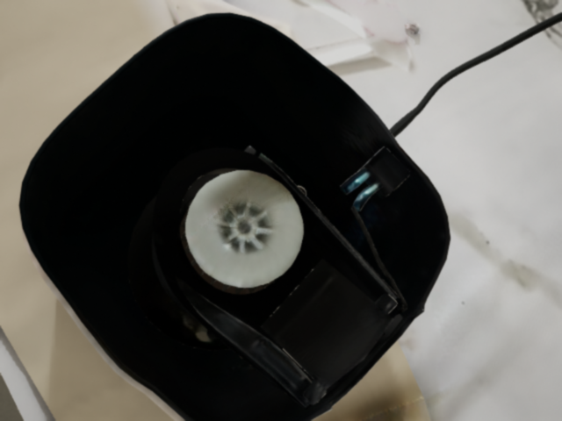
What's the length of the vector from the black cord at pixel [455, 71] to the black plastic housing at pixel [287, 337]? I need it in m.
About 0.197 m.
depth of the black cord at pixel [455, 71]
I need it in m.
About 0.786 m.
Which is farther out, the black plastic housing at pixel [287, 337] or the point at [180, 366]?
The point at [180, 366].
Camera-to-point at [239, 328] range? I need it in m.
About 0.688 m.
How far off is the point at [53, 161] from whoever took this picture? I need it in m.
About 0.725 m.
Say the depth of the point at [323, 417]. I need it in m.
About 0.820 m.
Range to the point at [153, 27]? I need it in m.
About 0.848 m.
